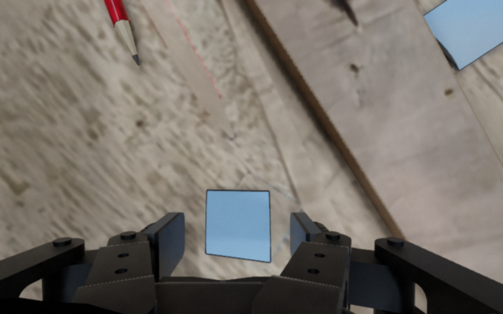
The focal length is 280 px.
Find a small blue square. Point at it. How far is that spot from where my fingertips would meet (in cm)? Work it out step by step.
Where the fingertips would meet: at (236, 234), depth ≈ 13.5 cm
Small blue square: at (234, 210), depth ≈ 15.4 cm
Forward = object depth - fingertip depth = 15.4 - 13.5 = 1.9 cm
Right of the fingertips ≈ -0.2 cm
Down from the fingertips ≈ -0.8 cm
Total distance = sqrt(forward^2 + right^2 + down^2) = sqrt(1.9^2 + (-0.2)^2 + (-0.8)^2) = 2.1 cm
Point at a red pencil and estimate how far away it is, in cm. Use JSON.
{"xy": [126, 35], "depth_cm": 14.6}
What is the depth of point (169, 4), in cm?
15.3
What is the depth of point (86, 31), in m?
0.154
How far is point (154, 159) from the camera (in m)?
0.156
